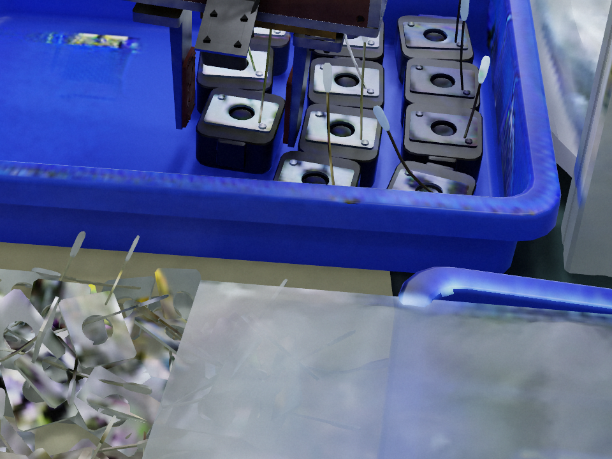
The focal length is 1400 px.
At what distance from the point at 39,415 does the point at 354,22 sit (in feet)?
0.836

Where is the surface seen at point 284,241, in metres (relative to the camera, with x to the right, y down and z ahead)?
(-0.011, 0.006, 0.744)

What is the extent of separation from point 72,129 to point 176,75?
9.1cm

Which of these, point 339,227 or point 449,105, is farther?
point 449,105

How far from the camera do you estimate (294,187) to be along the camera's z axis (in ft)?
2.338

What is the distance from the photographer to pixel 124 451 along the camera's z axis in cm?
65.0

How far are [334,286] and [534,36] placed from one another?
0.209m

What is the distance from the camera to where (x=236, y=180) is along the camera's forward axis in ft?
2.343

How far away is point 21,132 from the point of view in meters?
0.830

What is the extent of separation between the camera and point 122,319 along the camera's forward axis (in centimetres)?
69.2

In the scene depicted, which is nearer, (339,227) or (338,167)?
(339,227)

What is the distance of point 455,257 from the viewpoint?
2.449 feet

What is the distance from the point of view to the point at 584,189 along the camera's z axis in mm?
739

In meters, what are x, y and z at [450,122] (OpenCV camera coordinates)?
(0.084, -0.062, 0.820)

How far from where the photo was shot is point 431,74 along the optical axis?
85.7cm

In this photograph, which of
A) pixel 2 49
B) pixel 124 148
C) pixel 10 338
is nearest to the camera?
pixel 10 338

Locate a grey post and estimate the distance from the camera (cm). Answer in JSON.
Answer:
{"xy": [595, 230], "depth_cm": 75.3}

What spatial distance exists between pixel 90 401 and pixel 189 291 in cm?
8.8
